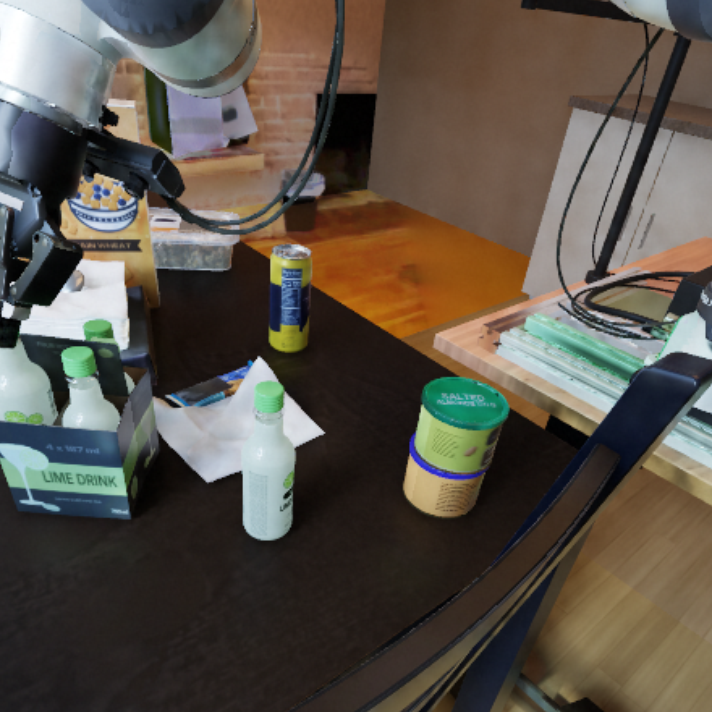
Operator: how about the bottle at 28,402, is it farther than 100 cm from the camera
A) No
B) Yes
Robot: A
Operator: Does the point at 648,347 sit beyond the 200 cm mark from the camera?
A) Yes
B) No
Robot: B
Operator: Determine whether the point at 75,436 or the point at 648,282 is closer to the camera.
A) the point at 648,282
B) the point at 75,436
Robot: B
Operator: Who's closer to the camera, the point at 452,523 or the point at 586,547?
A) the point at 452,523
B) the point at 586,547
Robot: A
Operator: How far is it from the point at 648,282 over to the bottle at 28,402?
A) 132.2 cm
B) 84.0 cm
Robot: A
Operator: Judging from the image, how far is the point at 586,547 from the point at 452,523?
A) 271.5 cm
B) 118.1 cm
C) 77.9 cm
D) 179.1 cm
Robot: B
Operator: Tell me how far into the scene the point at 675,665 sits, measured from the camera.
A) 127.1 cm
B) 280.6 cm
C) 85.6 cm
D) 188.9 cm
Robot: A
